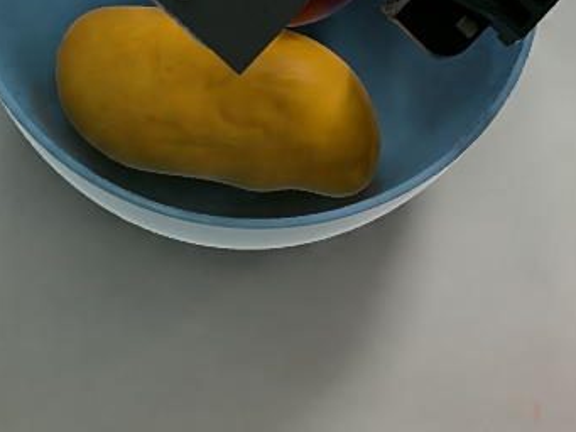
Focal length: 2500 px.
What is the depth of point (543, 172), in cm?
93.3
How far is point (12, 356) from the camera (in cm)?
88.9
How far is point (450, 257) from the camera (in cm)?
91.7
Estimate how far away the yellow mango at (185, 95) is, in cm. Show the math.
Real size ≈ 11.6 cm
Opposite edges: (56, 73), (379, 129)
Size in pixels = sqrt((379 - 56)^2 + (129 - 73)^2) = 328 px
Distance = focal length * real size / size in pixels = 2500 * 11.6 / 328 = 88.4 cm
